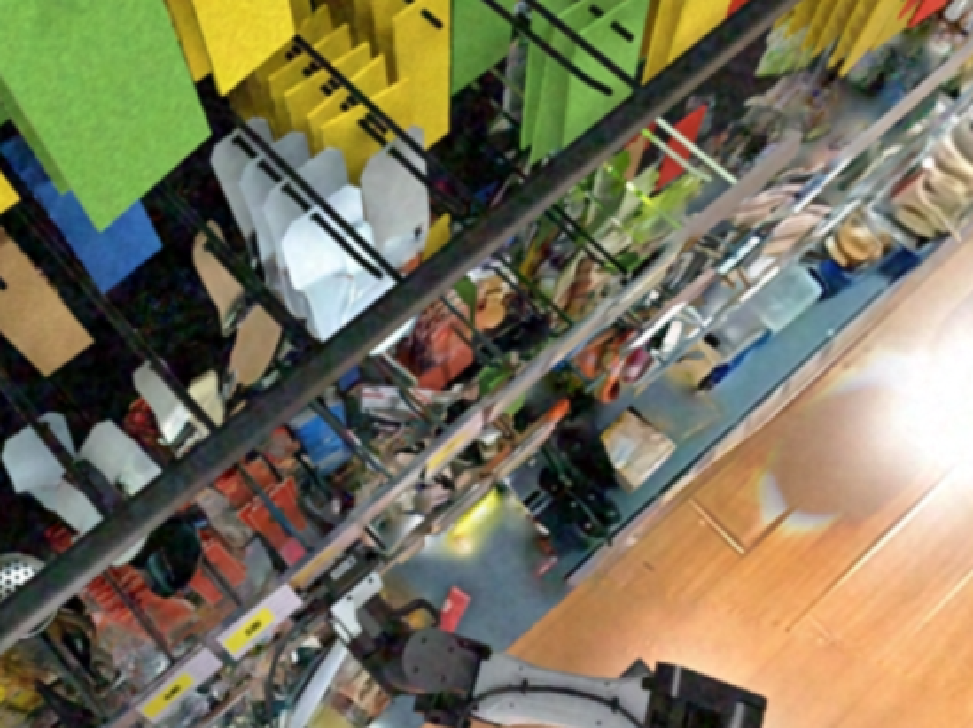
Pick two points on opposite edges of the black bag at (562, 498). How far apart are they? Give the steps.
Real size ≈ 16.4 cm
Edge pixels: (539, 522), (607, 454)
Size in the image = sqrt((607 - 539)^2 + (522 - 454)^2) = 96 px
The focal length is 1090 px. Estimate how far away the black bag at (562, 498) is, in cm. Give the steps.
Distance from the camera = focal length * real size / size in the image = 1090 * 16.4 / 96 = 186.2 cm
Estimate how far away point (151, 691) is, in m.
0.884
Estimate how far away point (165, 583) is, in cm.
86.1
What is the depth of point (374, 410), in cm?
119.0
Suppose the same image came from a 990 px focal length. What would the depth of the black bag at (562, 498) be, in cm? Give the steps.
Distance from the camera = focal length * real size / size in the image = 990 * 16.4 / 96 = 169.1 cm
